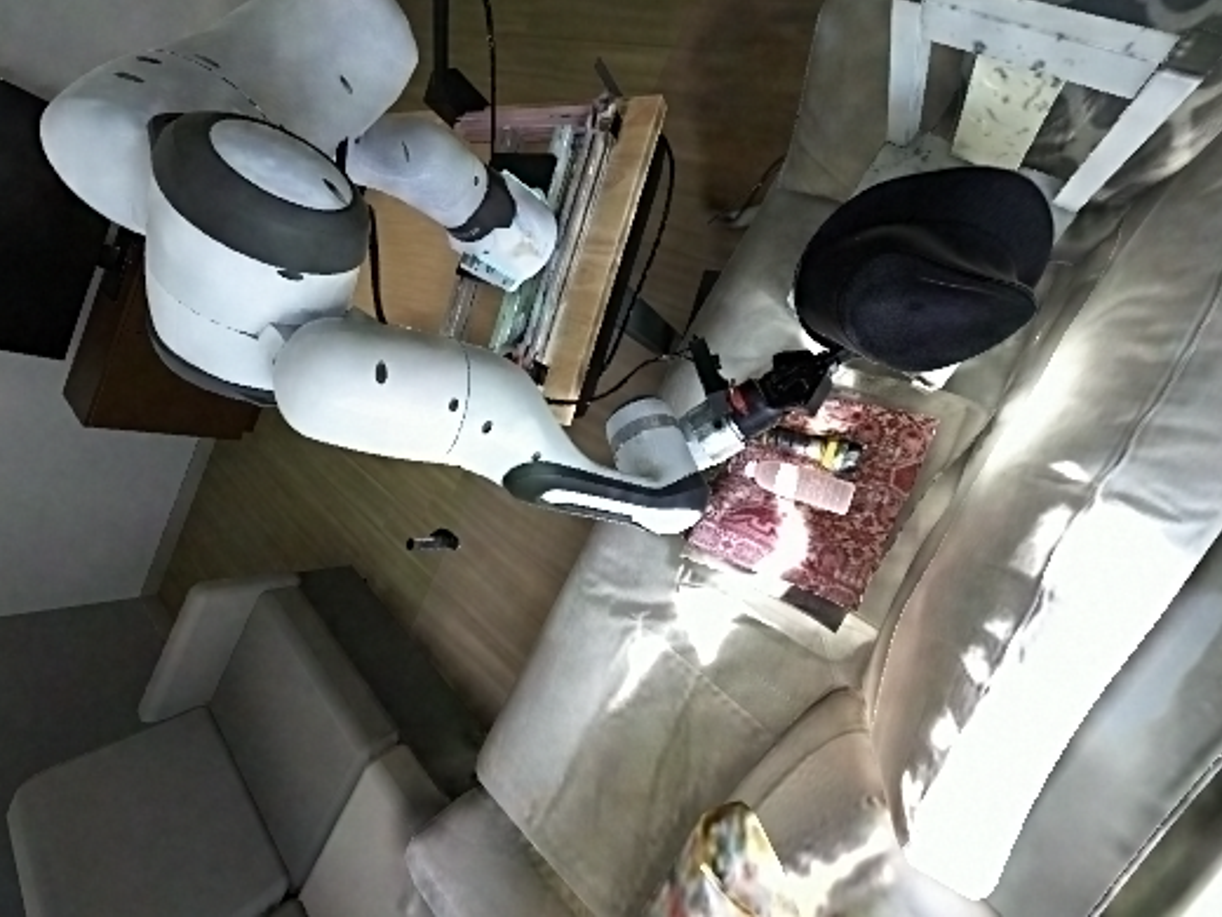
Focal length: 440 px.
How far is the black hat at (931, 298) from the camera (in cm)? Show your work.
Physical size ≈ 20.2 cm
Opposite edges: (906, 174), (945, 366)
Size in pixels = √((945 - 906)² + (366 - 174)²) = 196 px
Distance = focal length × physical size / size in pixels = 440 × 20.2 / 196 = 45.3 cm
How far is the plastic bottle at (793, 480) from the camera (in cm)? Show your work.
Physical size ≈ 17.8 cm
Opposite edges: (754, 467), (850, 499)
Size in pixels = √((850 - 754)² + (499 - 467)²) = 101 px
Distance = focal length × physical size / size in pixels = 440 × 17.8 / 101 = 77.5 cm
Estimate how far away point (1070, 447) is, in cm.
51.3
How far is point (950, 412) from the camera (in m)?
0.765
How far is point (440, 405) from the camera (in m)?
0.333
